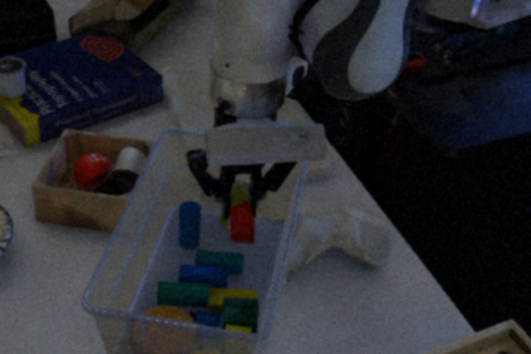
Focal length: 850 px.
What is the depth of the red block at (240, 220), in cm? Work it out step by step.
True size ≈ 4.9 cm
Edge pixels: (240, 204), (240, 242)
Size in the image = 242 - 204 = 38 px
Distance = focal length · true size / size in the image = 850 · 4.9 / 38 = 109.6 cm
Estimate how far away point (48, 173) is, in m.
1.14
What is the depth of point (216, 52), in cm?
93.5
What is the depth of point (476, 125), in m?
1.16
